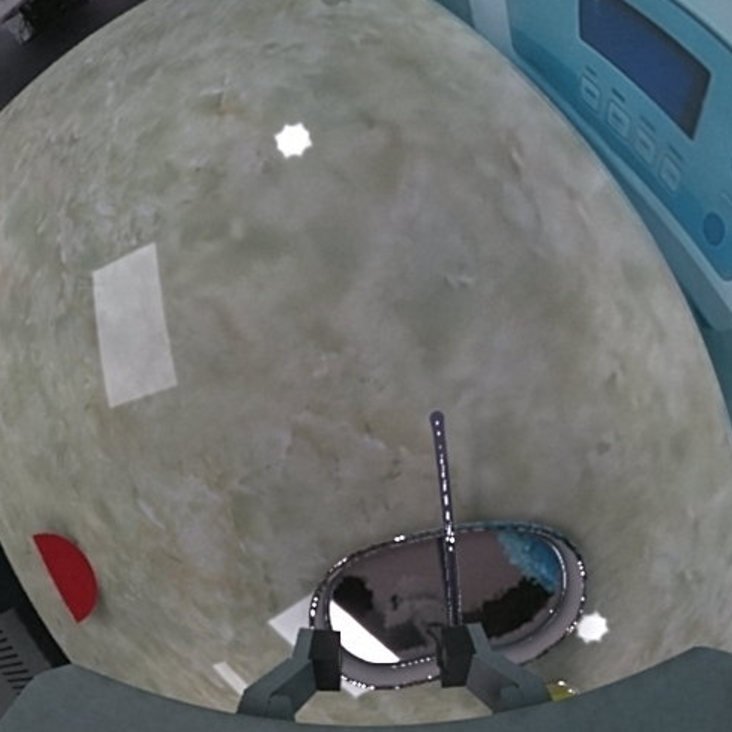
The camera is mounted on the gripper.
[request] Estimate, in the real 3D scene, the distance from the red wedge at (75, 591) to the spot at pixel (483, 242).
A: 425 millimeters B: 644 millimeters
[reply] A
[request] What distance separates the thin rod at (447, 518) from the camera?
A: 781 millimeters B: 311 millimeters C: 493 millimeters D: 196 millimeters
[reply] D
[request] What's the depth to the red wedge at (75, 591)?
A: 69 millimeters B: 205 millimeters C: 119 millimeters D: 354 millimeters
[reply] B
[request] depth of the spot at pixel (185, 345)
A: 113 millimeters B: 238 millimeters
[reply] B
